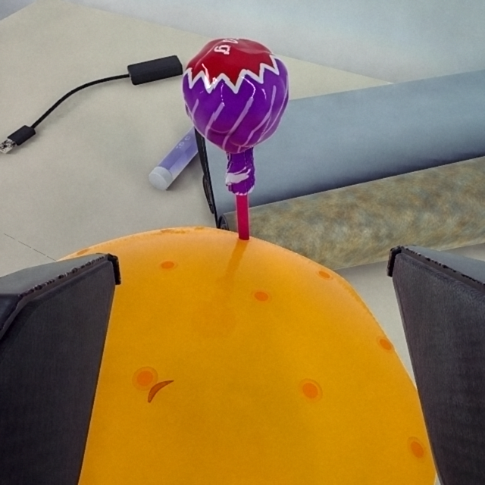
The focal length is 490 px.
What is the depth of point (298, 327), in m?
0.131
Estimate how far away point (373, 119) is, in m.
0.412
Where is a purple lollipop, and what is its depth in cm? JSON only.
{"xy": [248, 81], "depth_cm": 11.3}
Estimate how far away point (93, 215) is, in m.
0.461
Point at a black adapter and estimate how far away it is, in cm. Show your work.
Location: (154, 70)
Endpoints: (129, 75), (181, 64)
Size in the image = √((181 - 129)² + (75 - 64)²) = 53 px
Real size ≈ 6.5 cm
Distance = focal length × real size / size in the image = 490 × 6.5 / 53 = 60.1 cm
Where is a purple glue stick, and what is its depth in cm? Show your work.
Location: (179, 151)
Endpoints: (169, 152), (185, 166)
Size in the image = √((185 - 169)² + (166 - 152)²) = 21 px
Real size ≈ 2.1 cm
Distance = focal length × real size / size in the image = 490 × 2.1 / 21 = 49.0 cm
